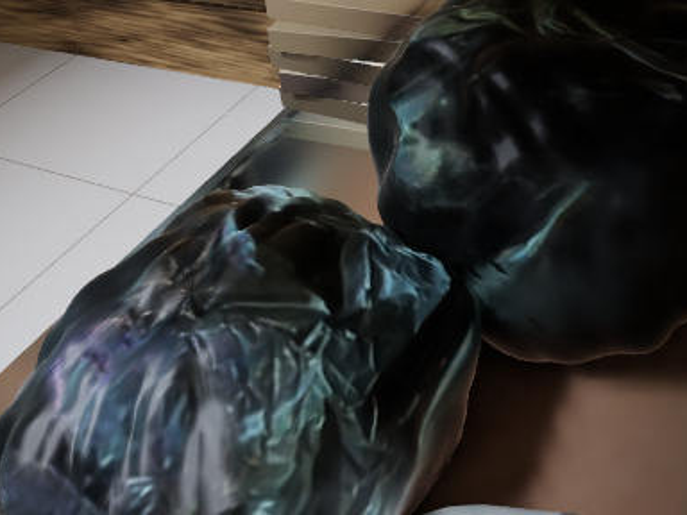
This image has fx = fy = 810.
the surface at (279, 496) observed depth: 17.9 inches
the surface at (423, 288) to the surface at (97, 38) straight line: 41.1 inches
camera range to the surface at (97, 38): 54.7 inches
